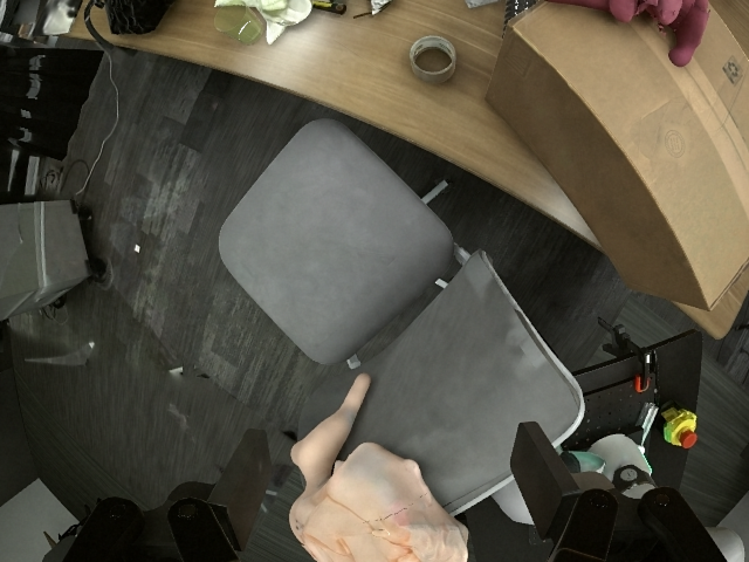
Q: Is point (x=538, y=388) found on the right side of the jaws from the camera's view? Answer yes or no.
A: Yes
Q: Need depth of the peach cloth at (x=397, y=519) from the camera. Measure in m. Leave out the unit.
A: 0.324
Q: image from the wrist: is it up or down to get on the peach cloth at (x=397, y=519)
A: down
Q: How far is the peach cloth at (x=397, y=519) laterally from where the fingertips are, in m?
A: right: 0.019
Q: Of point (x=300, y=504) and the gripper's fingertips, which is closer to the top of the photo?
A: The gripper's fingertips
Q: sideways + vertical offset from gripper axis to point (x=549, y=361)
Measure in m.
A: right: 0.191, then down: 0.085
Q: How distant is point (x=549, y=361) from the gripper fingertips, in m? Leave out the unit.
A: 0.307
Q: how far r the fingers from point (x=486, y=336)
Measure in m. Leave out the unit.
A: 0.326
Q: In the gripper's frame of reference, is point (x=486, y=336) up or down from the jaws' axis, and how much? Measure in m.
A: down: 0.077
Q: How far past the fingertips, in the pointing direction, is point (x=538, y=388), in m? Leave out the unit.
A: 0.199
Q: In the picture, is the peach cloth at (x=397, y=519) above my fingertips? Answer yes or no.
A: No
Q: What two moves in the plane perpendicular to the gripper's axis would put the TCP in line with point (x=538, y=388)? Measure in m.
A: right: 0.170, then down: 0.105
